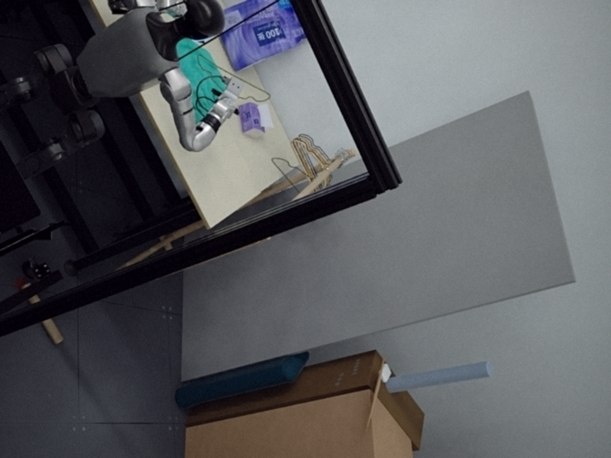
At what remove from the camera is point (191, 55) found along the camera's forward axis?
2.64 m

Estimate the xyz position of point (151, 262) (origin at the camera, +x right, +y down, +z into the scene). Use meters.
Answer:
(-0.338, 0.073, 1.550)

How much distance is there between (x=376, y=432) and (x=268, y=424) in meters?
0.50

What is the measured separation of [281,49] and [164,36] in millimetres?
933

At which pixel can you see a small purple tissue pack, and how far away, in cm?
(252, 120), 282.3 cm

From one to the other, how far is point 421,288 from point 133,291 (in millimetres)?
1313

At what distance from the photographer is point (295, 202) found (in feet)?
4.57

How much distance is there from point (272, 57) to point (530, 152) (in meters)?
1.16

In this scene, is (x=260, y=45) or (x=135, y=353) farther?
(x=135, y=353)

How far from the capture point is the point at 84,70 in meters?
2.13

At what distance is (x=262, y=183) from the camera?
9.334 feet

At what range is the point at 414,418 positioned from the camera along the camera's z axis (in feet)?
9.49

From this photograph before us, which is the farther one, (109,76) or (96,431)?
(96,431)

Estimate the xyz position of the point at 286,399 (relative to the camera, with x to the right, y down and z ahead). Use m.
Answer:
(-0.077, 0.700, 2.881)

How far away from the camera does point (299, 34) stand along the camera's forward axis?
290.0 centimetres

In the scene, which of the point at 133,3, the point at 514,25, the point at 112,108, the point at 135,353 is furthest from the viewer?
the point at 112,108

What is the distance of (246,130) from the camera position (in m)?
2.83

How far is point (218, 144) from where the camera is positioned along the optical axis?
267.5cm
